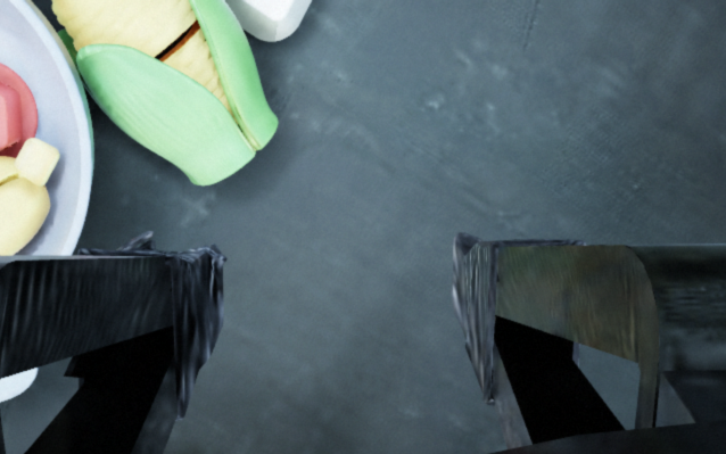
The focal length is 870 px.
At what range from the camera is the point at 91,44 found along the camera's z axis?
9.07 inches

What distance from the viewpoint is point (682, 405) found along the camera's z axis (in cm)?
6.3

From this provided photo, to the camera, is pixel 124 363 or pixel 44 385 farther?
pixel 44 385

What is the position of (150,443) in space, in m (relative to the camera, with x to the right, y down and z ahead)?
(-0.028, 0.028, 0.113)

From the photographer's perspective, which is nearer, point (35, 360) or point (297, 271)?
point (35, 360)

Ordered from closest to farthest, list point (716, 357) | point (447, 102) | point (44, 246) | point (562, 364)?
point (716, 357) < point (562, 364) < point (44, 246) < point (447, 102)

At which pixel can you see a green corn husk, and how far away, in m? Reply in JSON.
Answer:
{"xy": [253, 101], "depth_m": 0.257}

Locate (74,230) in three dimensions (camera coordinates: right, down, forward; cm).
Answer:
(-7.8, 0.1, 23.5)

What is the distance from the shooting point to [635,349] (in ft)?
0.237

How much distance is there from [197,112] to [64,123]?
0.050 meters

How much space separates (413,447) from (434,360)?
3.6 centimetres

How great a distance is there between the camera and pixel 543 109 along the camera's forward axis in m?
0.305

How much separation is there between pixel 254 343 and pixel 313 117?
0.272 ft

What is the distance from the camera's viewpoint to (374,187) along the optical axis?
0.992 ft

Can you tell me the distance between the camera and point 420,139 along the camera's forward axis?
30.1 centimetres

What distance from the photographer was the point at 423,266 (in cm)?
31.3

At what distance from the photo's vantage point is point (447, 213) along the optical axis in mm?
309

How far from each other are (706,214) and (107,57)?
0.222 metres
